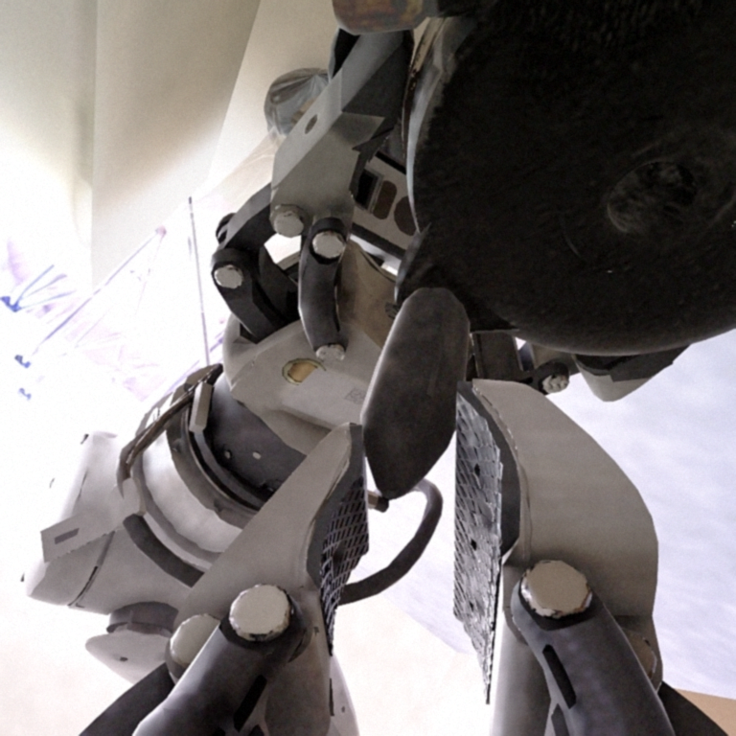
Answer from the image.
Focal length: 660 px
the dark pointed capsule at (406, 439) distance from viewpoint (m): 0.119
the surface at (315, 474) distance from viewpoint (m): 0.112
the surface at (511, 294) distance from viewpoint (m): 0.145
the surface at (484, 179) distance from viewpoint (m): 0.126
the surface at (296, 523) distance from viewpoint (m): 0.104
